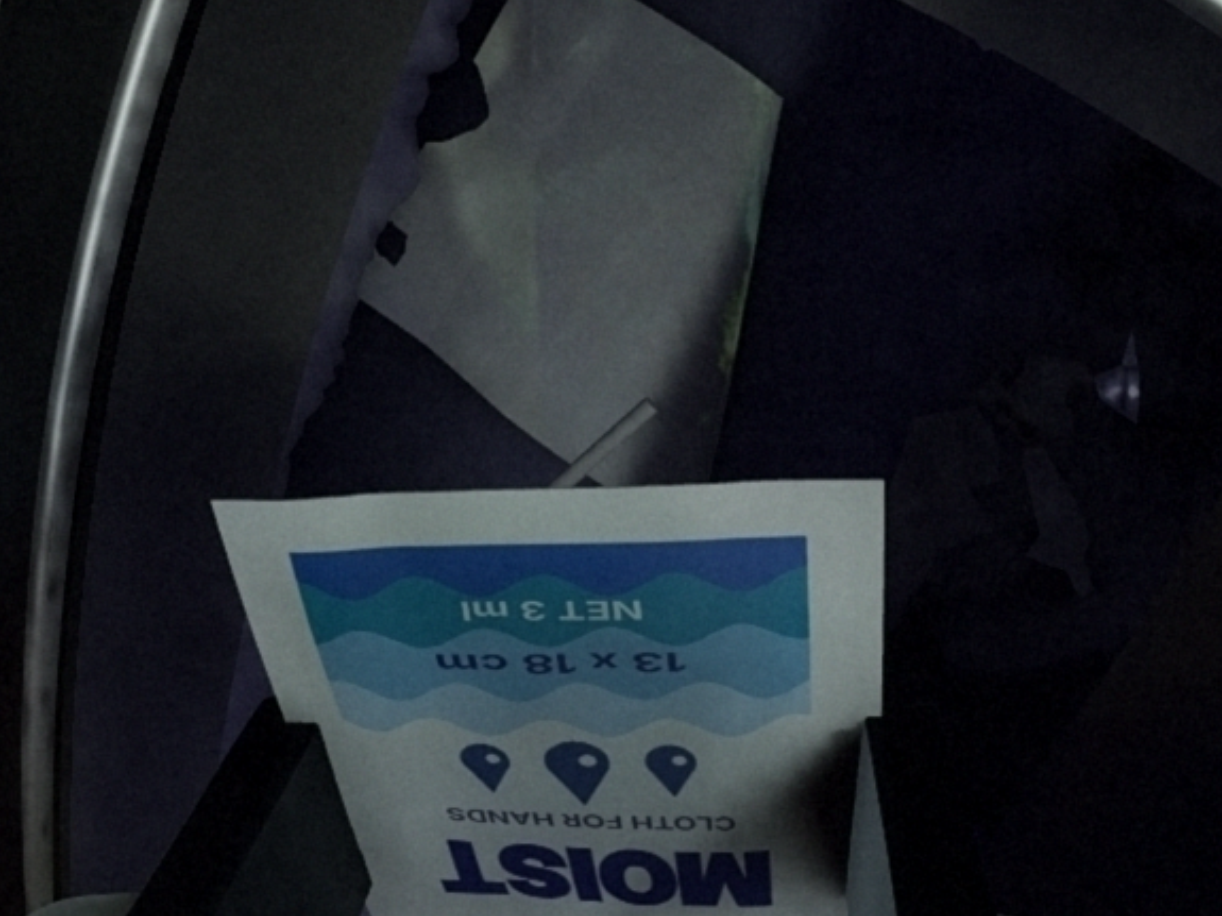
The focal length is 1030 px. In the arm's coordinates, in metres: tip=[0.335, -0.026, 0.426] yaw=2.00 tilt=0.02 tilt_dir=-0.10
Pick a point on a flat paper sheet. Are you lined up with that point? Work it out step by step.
Flat paper sheet: at (615, 243)
Where the gripper would land: (708, 233)
Gap right in the image: about -0.038 m
Gap up in the image: about -0.004 m
Image right, in the arm's axes = (cos(yaw), sin(yaw)) = (cos(2.00), sin(2.00)) = (-0.416, 0.909)
Image up, in the arm's axes = (-sin(yaw), cos(yaw)) = (-0.909, -0.416)
Move = gap right * image right + gap up * image up = -0.038 * (-0.416, 0.909) + (-0.004) * (-0.909, -0.416) = (0.019, -0.033) m
Goal = tip + move = (0.335, -0.026) + (0.019, -0.033) = (0.354, -0.059) m
Length of the move = sqrt(0.019^2 + (-0.033)^2) = 0.038 m
Lined up (within 0.02 m)? 0.038 >= 0.02, so no
